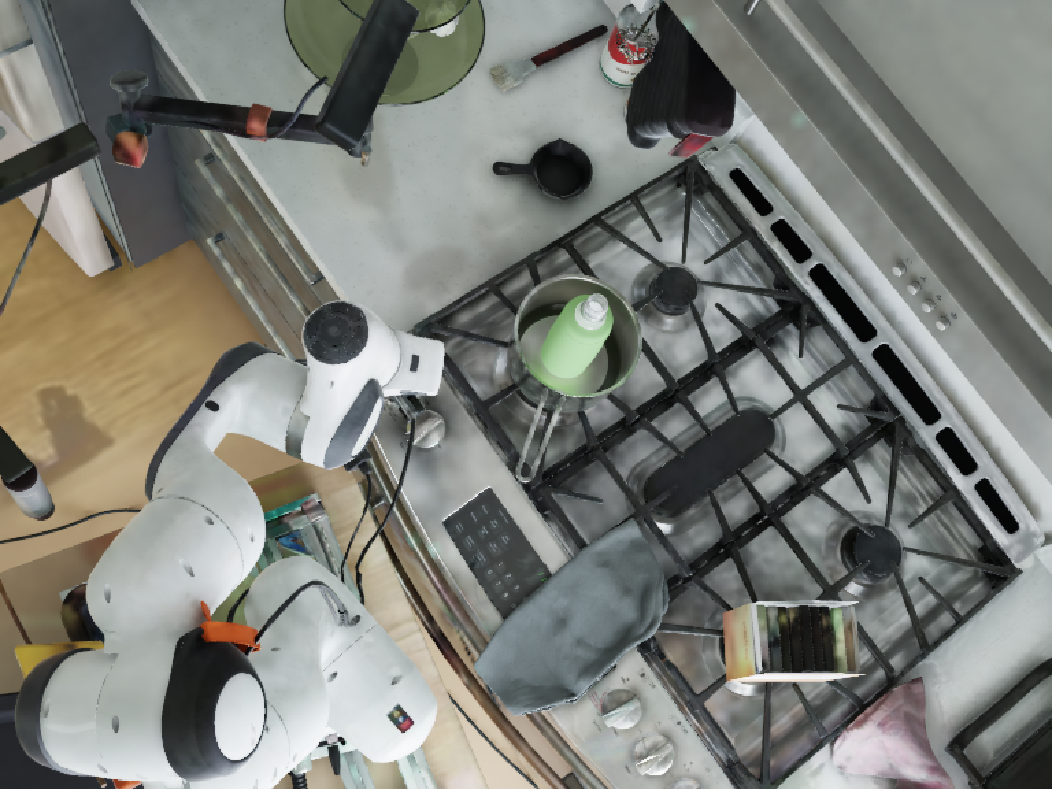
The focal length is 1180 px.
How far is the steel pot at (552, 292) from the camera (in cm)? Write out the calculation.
Physical size ≈ 14.8 cm
Edges: (512, 332), (591, 407)
Size in the image = √((591 - 512)² + (407 - 332)²) = 109 px
Distance = focal length × physical size / size in the image = 1180 × 14.8 / 109 = 160.2 cm
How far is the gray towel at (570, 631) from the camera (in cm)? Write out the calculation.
Physical size ≈ 27.7 cm
Edges: (497, 696), (656, 558)
Size in the image = √((656 - 497)² + (696 - 558)²) = 211 px
Distance = focal length × physical size / size in the image = 1180 × 27.7 / 211 = 154.9 cm
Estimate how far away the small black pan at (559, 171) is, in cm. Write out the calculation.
Physical size ≈ 7.1 cm
Edges: (537, 184), (555, 141)
Size in the image = √((555 - 537)² + (184 - 141)²) = 47 px
Distance = focal length × physical size / size in the image = 1180 × 7.1 / 47 = 178.3 cm
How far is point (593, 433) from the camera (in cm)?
161.7
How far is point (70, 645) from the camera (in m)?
1.349
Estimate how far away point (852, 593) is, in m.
1.693
